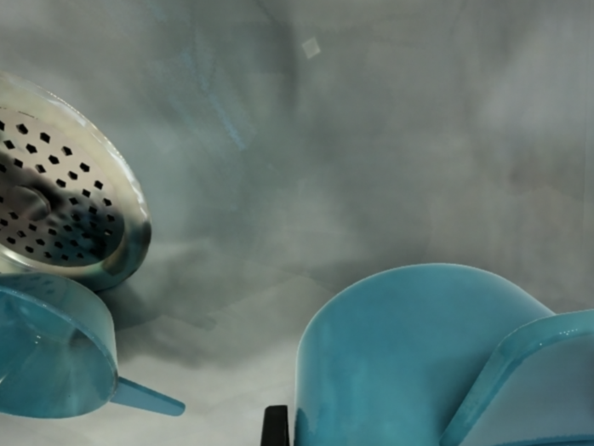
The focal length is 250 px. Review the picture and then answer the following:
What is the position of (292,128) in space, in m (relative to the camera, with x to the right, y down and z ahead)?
(-0.002, -0.037, 0.096)

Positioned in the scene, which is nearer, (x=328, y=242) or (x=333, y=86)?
(x=333, y=86)

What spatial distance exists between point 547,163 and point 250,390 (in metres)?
0.205

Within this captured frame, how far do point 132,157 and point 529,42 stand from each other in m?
0.147

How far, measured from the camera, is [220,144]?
0.099m

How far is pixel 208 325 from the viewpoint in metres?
0.148

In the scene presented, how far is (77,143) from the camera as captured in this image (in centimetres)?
10.0

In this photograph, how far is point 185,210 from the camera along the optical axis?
0.373 ft

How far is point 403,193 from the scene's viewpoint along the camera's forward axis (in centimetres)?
10.9

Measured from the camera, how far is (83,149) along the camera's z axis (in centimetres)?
10.1

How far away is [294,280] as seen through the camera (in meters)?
0.132

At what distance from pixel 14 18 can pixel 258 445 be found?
243 mm

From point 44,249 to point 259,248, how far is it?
0.118m

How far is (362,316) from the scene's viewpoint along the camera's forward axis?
6.8 cm

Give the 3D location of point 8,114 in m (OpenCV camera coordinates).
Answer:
(-0.119, -0.045, 0.098)

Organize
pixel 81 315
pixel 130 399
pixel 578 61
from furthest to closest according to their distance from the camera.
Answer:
1. pixel 130 399
2. pixel 81 315
3. pixel 578 61

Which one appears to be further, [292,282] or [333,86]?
[292,282]
